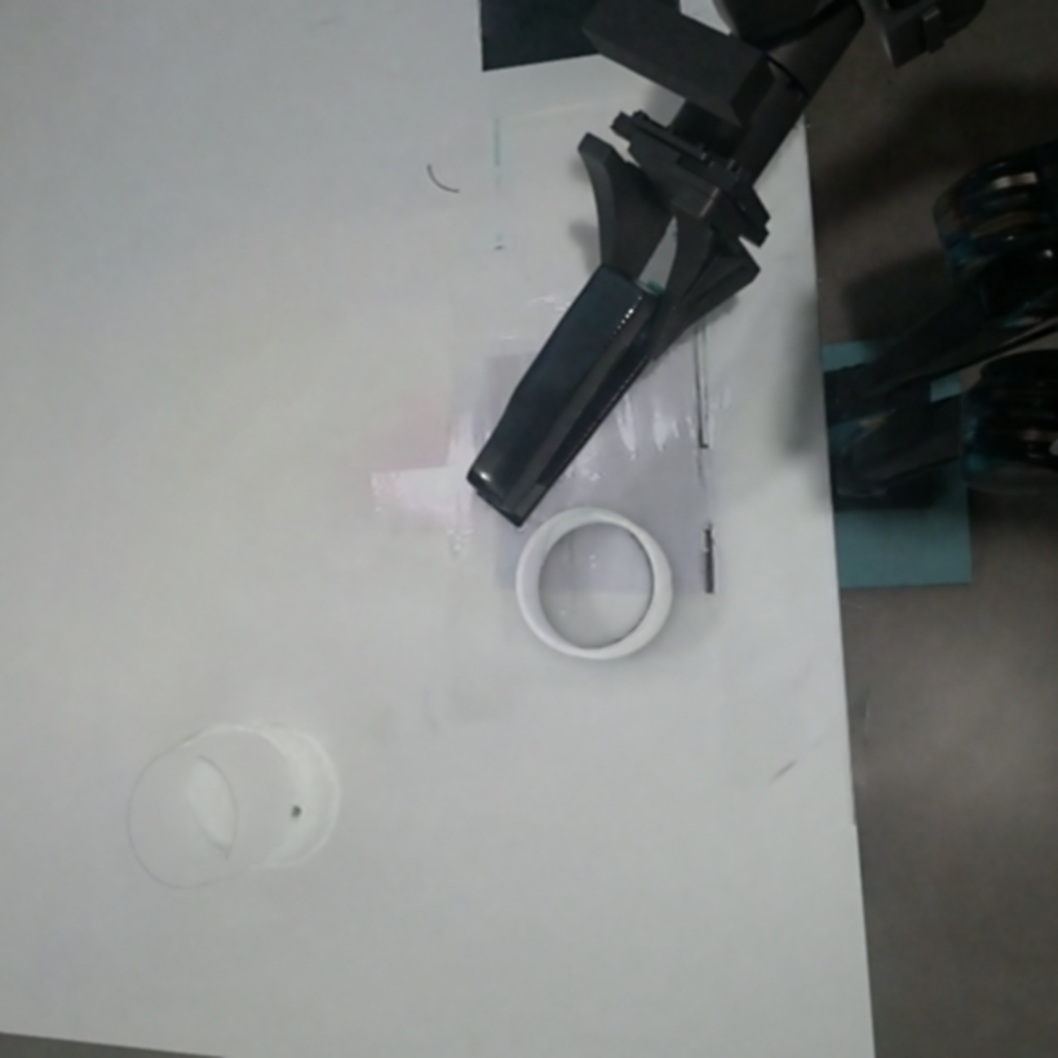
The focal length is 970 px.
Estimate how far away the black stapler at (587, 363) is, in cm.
55.2
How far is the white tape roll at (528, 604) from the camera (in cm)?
62.6
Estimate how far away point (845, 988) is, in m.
0.56
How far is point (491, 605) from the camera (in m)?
0.67
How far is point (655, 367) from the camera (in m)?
0.66
